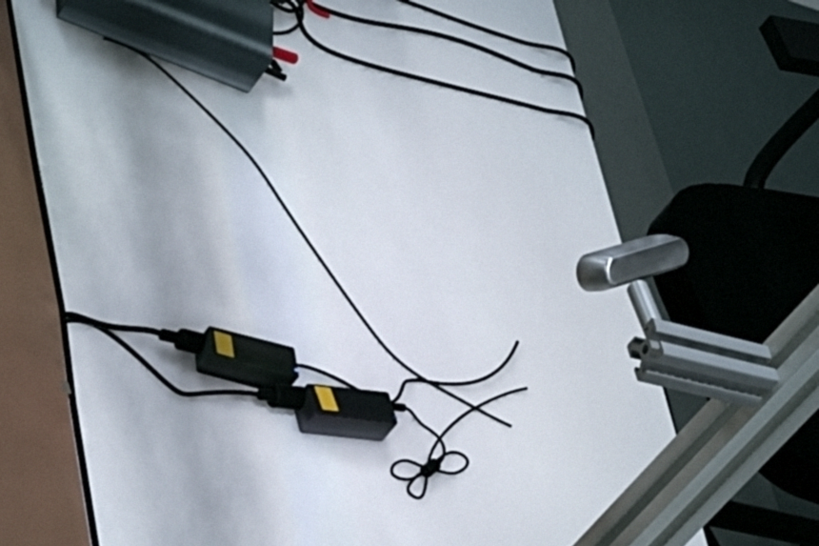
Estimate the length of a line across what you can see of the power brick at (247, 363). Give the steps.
Physical size ≈ 4.8 cm
Edge pixels: (242, 384), (254, 337)
Apparent size = √((254 - 242)² + (384 - 337)²) = 49 px
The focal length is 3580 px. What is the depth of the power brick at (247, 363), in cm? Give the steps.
Distance = focal length · physical size / apparent size = 3580 · 4.8 / 49 = 350.7 cm
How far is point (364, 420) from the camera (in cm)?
346.9
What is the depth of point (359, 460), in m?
3.48
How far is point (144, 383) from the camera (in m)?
3.38
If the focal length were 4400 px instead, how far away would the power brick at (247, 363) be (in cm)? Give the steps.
Distance = focal length · physical size / apparent size = 4400 · 4.8 / 49 = 431.0 cm
